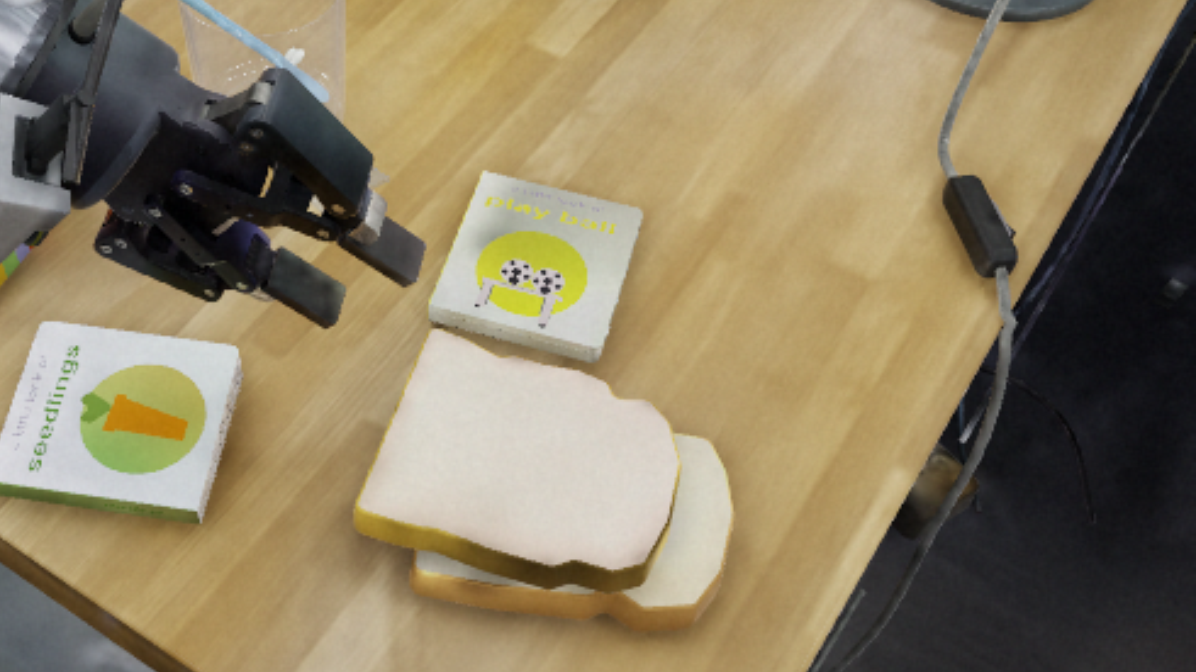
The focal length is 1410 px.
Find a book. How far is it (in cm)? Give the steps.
Location: (527, 283)
Opposite edges: (453, 243), (621, 287)
Apparent size = sqrt((621 - 453)**2 + (287 - 243)**2) = 174 px
Actual size ~ 9.0 cm
Distance from the camera = focal length * actual size / apparent size = 1410 * 9.0 / 174 = 72.9 cm
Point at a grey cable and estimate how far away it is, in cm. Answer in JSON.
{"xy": [909, 573], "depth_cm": 83.6}
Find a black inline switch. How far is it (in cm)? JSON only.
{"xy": [973, 217], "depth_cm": 74.8}
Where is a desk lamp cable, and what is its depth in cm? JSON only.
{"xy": [985, 35], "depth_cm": 82.8}
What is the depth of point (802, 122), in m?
0.82
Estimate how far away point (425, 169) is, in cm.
79.1
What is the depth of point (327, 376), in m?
0.70
